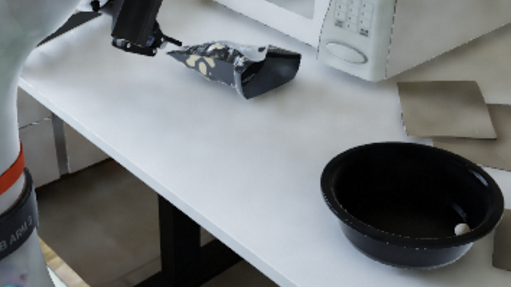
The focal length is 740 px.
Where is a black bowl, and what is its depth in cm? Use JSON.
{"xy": [426, 206], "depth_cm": 81.6}
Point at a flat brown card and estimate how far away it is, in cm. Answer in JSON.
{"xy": [458, 114], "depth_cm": 97.0}
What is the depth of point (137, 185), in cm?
216.8
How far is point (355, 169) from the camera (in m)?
0.83
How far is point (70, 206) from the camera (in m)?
2.10
